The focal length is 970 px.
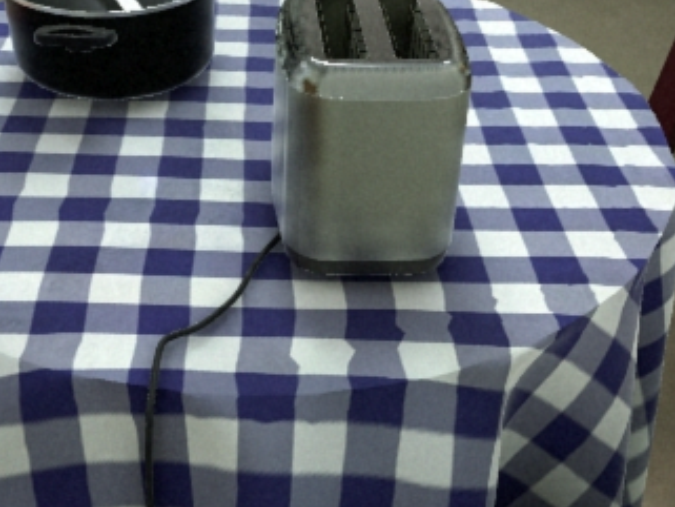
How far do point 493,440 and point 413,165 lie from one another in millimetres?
231

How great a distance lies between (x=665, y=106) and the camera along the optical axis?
179.0cm

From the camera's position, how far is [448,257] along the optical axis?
891 mm

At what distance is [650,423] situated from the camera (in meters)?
1.185

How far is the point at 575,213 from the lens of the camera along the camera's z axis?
0.962 m

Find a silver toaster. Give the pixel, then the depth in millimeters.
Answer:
[348, 62], 773 millimeters

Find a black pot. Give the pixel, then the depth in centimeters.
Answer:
(175, 45), 107.8 centimeters

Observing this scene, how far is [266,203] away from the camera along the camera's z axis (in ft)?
3.104

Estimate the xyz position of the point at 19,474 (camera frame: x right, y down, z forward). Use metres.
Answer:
(-0.252, 0.175, 0.746)

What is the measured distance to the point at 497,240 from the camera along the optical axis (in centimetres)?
91.7

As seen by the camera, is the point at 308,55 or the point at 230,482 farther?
the point at 308,55

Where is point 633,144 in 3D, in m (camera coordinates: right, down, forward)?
(0.316, -0.116, 1.078)

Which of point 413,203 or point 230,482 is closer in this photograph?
point 230,482

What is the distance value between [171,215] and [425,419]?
0.323m

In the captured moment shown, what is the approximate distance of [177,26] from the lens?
1068 millimetres

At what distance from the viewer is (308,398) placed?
73.8cm

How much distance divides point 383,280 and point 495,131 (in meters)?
0.305

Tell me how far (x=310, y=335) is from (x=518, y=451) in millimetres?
248
